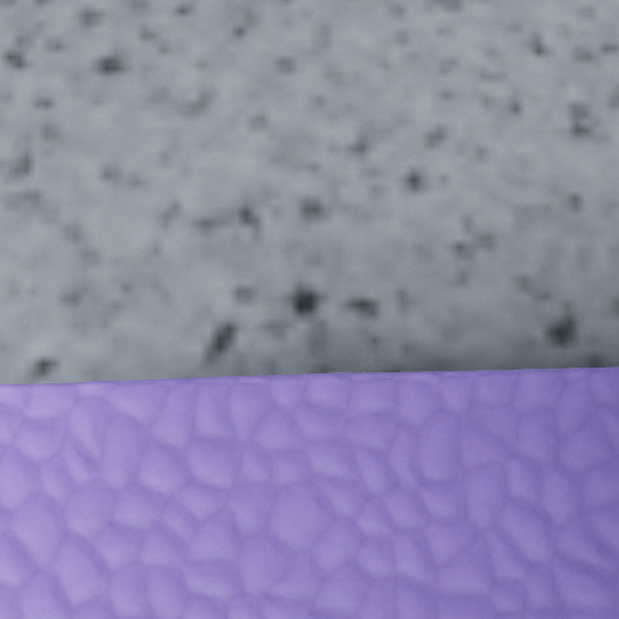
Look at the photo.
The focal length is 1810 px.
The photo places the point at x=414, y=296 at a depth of 20 cm.
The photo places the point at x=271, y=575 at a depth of 13 cm.
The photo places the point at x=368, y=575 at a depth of 13 cm.
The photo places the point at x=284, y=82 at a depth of 21 cm.
